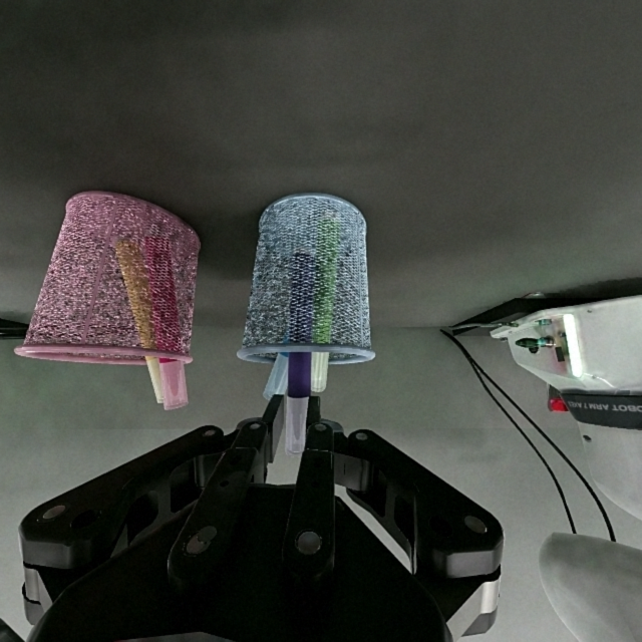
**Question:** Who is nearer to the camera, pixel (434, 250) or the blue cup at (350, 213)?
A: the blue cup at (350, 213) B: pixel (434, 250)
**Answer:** A

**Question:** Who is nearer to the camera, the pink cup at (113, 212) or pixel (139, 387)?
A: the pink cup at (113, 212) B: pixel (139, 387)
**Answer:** A

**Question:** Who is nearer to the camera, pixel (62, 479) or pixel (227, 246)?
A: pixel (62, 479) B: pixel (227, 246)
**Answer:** B

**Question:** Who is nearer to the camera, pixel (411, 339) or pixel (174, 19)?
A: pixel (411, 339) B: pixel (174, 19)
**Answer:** B

